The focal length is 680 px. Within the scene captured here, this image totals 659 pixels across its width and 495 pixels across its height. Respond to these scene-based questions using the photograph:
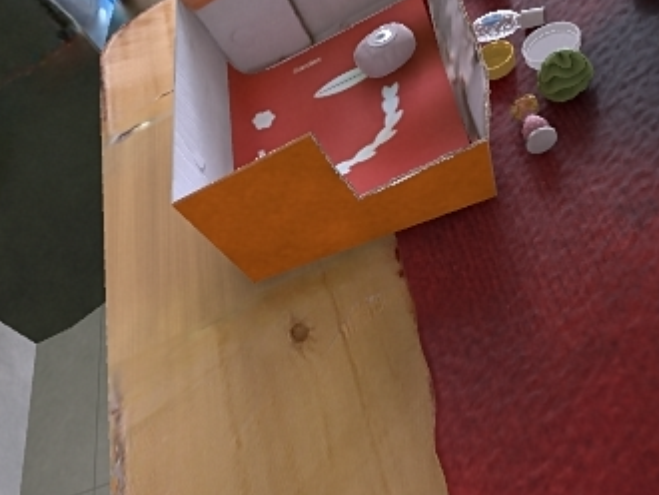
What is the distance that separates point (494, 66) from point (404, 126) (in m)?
0.09

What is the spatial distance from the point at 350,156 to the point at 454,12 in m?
0.14

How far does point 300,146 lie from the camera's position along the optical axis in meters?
0.47

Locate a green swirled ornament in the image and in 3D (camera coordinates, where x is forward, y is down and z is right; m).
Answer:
[568,62], at (0.532, -0.129, 0.169)

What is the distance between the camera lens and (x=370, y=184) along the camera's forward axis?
23.06 inches

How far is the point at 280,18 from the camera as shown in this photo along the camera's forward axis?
2.344ft

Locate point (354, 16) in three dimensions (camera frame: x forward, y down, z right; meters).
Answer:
(0.724, -0.227, 0.021)

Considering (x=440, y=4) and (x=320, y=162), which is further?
(x=440, y=4)

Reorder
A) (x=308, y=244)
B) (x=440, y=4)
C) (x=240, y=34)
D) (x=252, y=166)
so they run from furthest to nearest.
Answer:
(x=240, y=34) > (x=440, y=4) > (x=308, y=244) > (x=252, y=166)

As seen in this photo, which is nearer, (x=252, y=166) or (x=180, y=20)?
(x=252, y=166)

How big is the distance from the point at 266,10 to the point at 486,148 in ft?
1.04

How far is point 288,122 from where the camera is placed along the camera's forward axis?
0.68 metres

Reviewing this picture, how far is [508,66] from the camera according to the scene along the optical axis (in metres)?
0.59

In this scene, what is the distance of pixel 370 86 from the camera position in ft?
2.16

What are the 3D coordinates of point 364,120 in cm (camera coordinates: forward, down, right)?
(63.5, -11.0, 2.8)

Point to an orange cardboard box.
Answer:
[238,14]

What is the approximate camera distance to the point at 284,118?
688mm

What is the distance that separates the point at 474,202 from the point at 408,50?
0.586ft

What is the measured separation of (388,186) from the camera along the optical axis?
51.1 cm
